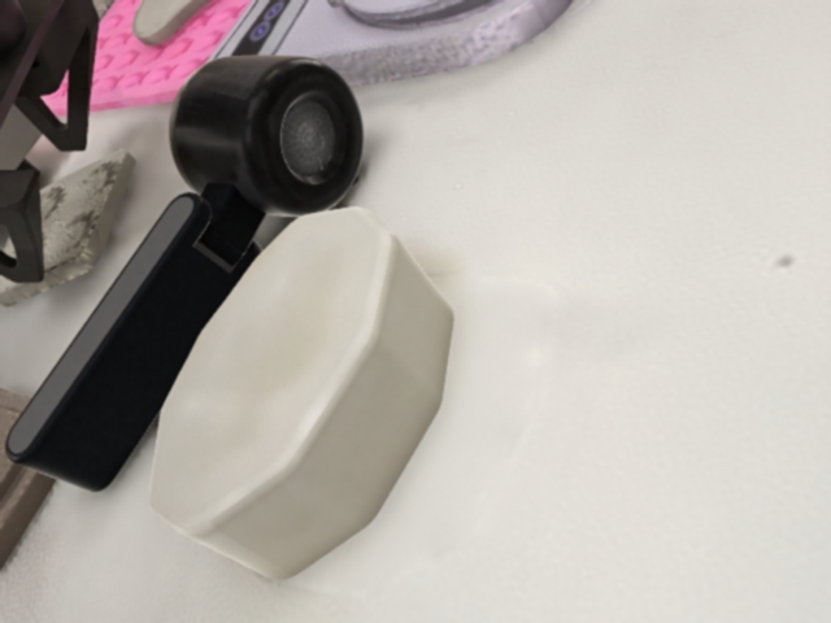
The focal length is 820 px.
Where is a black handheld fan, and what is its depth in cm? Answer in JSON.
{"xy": [243, 169], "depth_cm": 28.8}
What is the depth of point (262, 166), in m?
0.28
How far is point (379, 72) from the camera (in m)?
0.35
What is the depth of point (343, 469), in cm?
21.4
